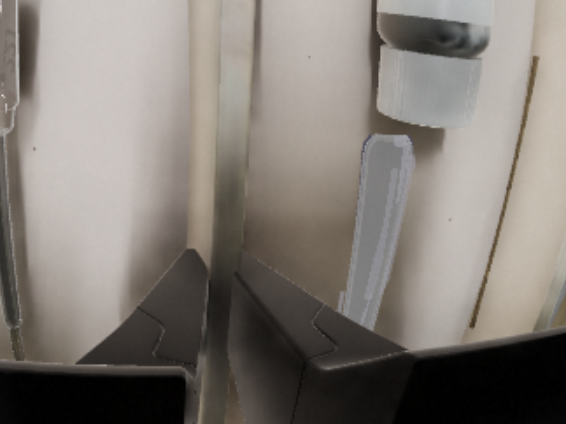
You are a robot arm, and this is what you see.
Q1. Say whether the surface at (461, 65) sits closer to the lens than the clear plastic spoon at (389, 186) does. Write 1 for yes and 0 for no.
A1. 1

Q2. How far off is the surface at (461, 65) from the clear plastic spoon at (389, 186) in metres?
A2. 0.035 meters

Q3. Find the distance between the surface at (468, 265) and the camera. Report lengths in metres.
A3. 0.139 meters

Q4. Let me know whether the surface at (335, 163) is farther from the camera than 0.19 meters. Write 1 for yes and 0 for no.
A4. 0

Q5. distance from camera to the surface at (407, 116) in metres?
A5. 0.094 meters

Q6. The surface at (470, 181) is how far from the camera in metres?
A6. 0.128 meters

